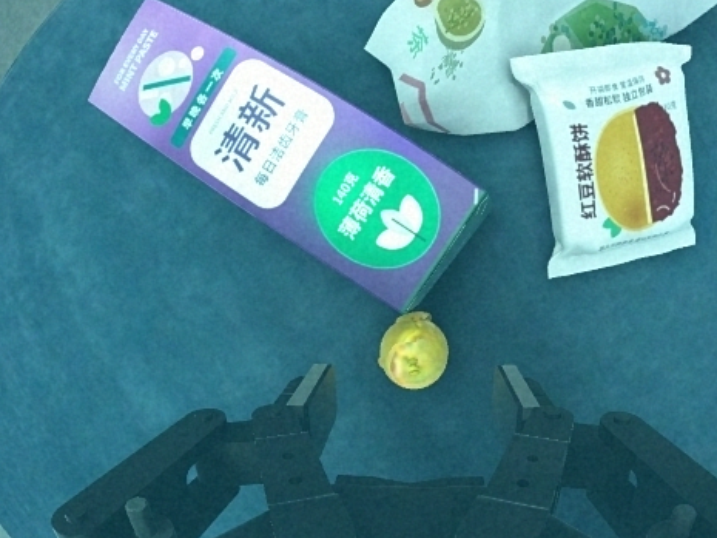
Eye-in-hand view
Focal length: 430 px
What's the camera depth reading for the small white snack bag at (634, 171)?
approximately 149mm
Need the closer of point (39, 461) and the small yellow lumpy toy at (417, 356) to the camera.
the small yellow lumpy toy at (417, 356)
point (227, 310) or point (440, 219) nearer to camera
point (440, 219)
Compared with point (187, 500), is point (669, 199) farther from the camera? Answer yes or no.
yes
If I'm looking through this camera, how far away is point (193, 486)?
approximately 105mm
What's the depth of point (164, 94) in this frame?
approximately 164mm
